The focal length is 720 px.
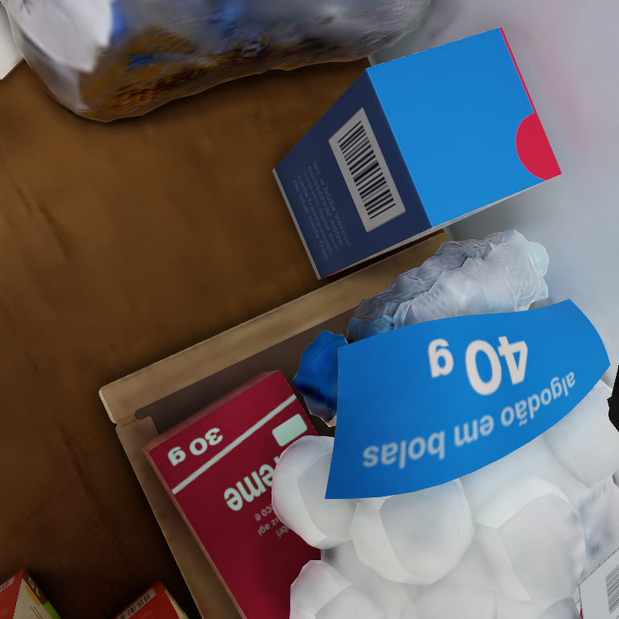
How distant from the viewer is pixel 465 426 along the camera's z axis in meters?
0.175

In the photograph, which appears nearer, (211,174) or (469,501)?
(469,501)

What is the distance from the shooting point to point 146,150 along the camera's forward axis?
291 millimetres

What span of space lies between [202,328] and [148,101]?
8.9cm

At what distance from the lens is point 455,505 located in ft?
0.620

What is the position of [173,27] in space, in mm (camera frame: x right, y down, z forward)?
(-45, -93, 239)

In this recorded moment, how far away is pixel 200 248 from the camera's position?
0.293m

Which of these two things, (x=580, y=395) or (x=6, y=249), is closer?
(x=580, y=395)

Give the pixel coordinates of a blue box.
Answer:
(341,199)

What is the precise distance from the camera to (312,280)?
1.007ft

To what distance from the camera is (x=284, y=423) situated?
25.6 cm

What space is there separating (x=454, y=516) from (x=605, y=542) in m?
0.059

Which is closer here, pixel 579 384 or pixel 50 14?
pixel 579 384

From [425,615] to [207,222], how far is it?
173 millimetres

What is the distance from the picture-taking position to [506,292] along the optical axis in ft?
0.701

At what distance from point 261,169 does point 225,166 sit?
0.051 feet

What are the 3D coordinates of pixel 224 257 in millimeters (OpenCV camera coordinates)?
(-35, -21, 296)

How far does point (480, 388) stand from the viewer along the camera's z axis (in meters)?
0.178
